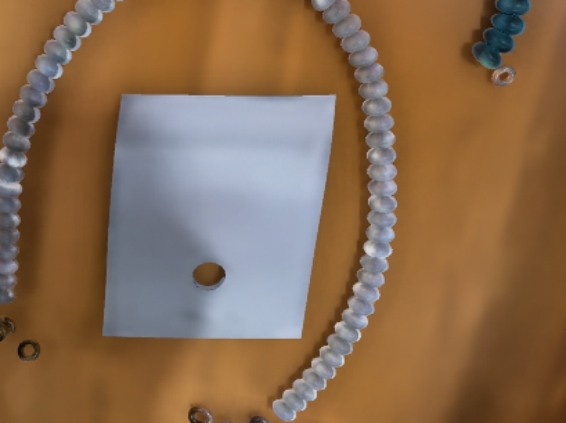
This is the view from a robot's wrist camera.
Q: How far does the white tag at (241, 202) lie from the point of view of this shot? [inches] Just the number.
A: 5.5
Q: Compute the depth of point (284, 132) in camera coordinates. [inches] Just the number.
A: 5.4
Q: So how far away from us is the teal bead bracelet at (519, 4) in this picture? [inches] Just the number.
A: 5.2
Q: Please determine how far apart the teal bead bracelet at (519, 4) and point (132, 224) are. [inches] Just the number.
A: 2.3
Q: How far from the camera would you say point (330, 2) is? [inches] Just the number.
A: 5.2
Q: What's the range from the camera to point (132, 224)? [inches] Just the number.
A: 5.5
